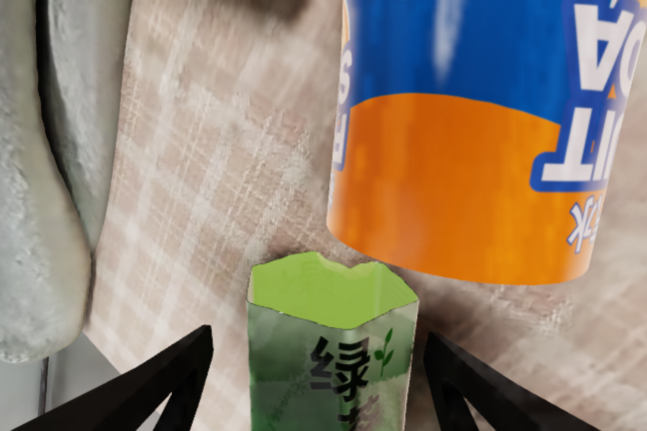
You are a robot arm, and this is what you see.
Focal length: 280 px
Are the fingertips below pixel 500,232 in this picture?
Yes.
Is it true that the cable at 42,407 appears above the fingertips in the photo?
No.
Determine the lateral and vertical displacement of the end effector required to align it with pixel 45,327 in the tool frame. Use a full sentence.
To line the gripper up with pixel 45,327 in its own frame, it should move 7.2 in left and 2.2 in down.
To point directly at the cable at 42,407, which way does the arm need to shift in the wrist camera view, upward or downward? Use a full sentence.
To point right at the cable at 42,407, the image-frame shift for the gripper is down.
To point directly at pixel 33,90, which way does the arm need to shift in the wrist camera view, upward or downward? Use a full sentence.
To point right at pixel 33,90, the image-frame shift for the gripper is up.
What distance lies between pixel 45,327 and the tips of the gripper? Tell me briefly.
Straight-line range from the fingertips to pixel 45,327: 7.8 in.
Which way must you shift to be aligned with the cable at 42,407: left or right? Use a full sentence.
To reach the cable at 42,407, the hand has to go left.
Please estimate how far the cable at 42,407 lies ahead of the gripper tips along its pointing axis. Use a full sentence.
Along the gripper's pointing direction, the cable at 42,407 lies ahead of the fingertips by 2.7 in.
